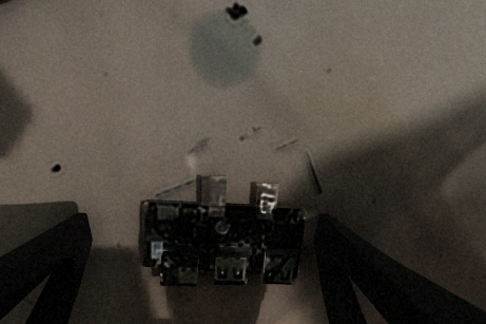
the spot at pixel x=167, y=208 L/R of the jaws: left
fingertip move to the spot at pixel x=163, y=228 (L/R, U/D, F/B): 1.6 centimeters to the left, 0.7 centimeters down, 0.6 centimeters forward
fingertip plane to the black circuit board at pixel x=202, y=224: 0.7 centimeters
